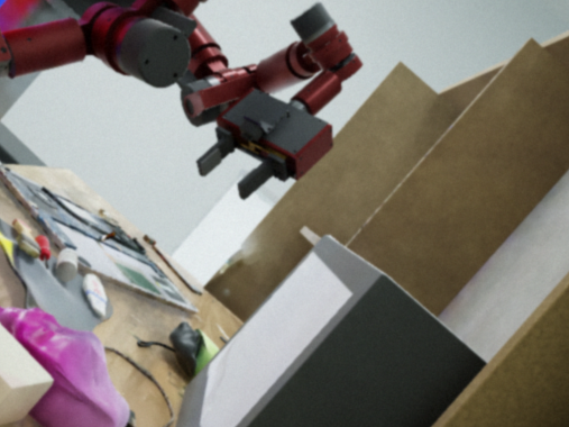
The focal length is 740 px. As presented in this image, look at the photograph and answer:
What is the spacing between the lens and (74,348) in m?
0.540

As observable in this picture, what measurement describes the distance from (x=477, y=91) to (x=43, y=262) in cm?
85.7

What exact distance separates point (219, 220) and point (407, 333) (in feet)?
6.204

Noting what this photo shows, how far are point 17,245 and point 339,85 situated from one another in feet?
1.824

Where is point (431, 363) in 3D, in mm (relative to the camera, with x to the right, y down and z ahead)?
(96, 98, 493)

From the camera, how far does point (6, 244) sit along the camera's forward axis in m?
0.747

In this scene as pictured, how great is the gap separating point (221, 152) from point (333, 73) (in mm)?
214

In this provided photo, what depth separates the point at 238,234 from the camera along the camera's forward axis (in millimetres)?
2365

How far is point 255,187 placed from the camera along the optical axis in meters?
1.016

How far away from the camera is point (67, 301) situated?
0.762 meters

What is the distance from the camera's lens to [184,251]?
2357 mm

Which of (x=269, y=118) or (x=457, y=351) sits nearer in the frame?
(x=457, y=351)

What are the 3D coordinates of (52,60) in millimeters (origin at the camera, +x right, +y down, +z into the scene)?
(-220, -145, 692)

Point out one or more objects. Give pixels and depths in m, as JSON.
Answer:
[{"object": "paint brush", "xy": [27, 245], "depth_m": 0.746}, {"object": "white glue tube", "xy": [98, 300], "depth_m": 0.834}, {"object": "green folded umbrella", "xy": [200, 348], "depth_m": 0.885}]

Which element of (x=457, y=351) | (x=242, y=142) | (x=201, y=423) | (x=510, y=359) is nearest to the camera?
(x=510, y=359)

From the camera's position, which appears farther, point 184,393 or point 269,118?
point 269,118

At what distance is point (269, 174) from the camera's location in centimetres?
102.9

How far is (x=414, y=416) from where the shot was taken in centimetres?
49.4
